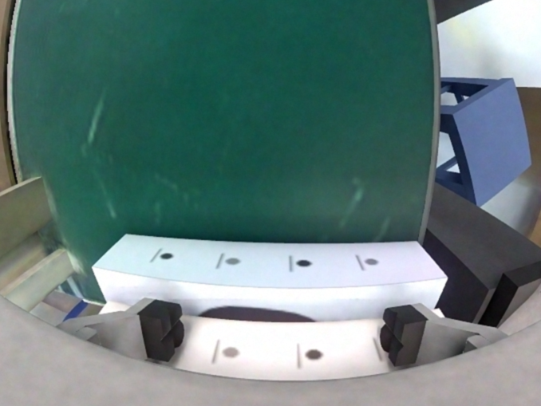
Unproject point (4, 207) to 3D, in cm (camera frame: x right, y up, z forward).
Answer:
(-15.6, -0.4, 8.5)

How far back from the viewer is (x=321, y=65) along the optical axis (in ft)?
0.301

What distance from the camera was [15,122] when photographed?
0.339 ft

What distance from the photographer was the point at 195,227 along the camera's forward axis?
0.121 m

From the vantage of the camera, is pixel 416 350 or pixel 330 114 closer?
pixel 416 350

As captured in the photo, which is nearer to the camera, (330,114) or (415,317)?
(415,317)

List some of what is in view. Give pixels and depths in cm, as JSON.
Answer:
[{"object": "white product box", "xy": [337, 274], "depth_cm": 9.6}]

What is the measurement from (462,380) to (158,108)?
0.134m

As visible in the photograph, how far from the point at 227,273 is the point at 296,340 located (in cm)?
3.8

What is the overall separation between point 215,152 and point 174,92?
0.034m

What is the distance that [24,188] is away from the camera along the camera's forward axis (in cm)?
10.1

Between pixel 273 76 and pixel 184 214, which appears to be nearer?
pixel 273 76

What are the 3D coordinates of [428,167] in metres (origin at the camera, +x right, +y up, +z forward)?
(0.077, 0.017, 0.104)

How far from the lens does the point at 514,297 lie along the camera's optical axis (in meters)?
0.112

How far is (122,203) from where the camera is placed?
11.9 centimetres

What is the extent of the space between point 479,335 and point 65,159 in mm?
202

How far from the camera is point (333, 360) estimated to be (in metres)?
0.076

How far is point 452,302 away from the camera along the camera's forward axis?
18.3 cm
